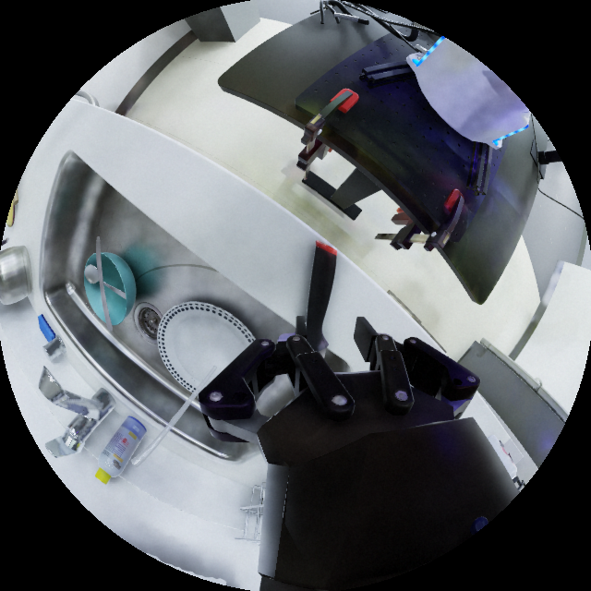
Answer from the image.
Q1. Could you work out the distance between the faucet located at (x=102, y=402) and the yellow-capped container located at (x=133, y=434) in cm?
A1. about 10.6 cm

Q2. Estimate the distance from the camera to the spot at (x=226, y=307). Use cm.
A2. about 38.8 cm

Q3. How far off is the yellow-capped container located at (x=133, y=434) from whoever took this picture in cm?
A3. about 29.3 cm

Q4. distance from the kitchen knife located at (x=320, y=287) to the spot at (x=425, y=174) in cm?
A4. about 21.5 cm

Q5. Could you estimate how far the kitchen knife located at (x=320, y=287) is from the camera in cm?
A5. about 20.9 cm

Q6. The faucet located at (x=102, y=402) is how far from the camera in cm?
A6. about 28.1 cm

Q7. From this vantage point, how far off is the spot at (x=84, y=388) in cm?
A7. about 30.1 cm

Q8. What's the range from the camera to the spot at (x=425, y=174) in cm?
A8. about 20.6 cm

